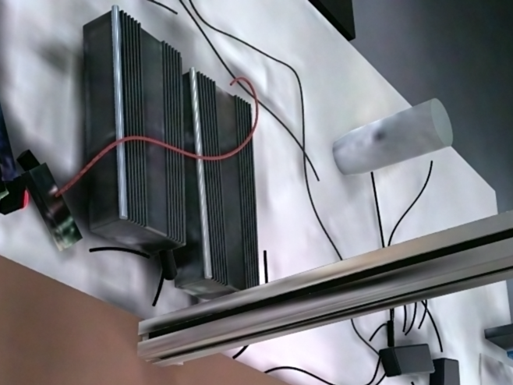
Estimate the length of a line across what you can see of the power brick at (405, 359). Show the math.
Physical size ~ 4.9 cm
Endpoints: (404, 345), (407, 376)
Size in the image = sqrt((407 - 404)**2 + (376 - 345)**2) = 31 px
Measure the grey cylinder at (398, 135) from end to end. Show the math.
Physical size ~ 18.2 cm
Endpoints: (333, 158), (449, 119)
Size in the image = sqrt((449 - 333)**2 + (158 - 119)**2) = 122 px
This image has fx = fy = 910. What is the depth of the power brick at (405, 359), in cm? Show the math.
Depth = focal length * physical size / size in the image = 910 * 4.9 / 31 = 143.8 cm
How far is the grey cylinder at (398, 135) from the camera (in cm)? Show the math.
Depth = focal length * physical size / size in the image = 910 * 18.2 / 122 = 135.8 cm
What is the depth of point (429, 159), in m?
1.784
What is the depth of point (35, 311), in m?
0.846
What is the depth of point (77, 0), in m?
1.015
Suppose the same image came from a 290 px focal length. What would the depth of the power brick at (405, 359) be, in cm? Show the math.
Depth = focal length * physical size / size in the image = 290 * 4.9 / 31 = 45.8 cm
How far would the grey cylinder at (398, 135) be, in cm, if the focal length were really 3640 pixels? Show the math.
Depth = focal length * physical size / size in the image = 3640 * 18.2 / 122 = 543.0 cm
